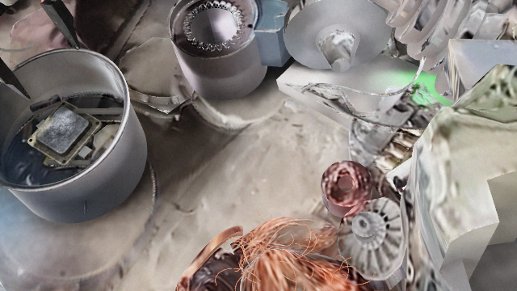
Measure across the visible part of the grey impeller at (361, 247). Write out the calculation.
True size ≈ 6.5 cm
Endpoints: (339, 251), (403, 241)
Apparent size = sqrt((403 - 339)^2 + (251 - 241)^2) = 65 px
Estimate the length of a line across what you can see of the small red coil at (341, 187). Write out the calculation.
True size ≈ 5.7 cm
Endpoints: (322, 200), (368, 171)
Apparent size = sqrt((368 - 322)^2 + (200 - 171)^2) = 54 px
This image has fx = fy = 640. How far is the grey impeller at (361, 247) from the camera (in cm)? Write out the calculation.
Depth = focal length * true size / apparent size = 640 * 6.5 / 65 = 64.0 cm
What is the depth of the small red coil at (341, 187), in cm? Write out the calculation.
Depth = focal length * true size / apparent size = 640 * 5.7 / 54 = 67.6 cm
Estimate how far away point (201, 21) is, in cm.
78.5
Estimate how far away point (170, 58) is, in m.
0.816
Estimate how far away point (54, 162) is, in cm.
71.1
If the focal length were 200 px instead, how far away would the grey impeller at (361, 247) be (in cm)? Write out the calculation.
Depth = focal length * true size / apparent size = 200 * 6.5 / 65 = 20.0 cm
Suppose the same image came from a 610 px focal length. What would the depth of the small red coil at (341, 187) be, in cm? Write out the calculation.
Depth = focal length * true size / apparent size = 610 * 5.7 / 54 = 64.4 cm
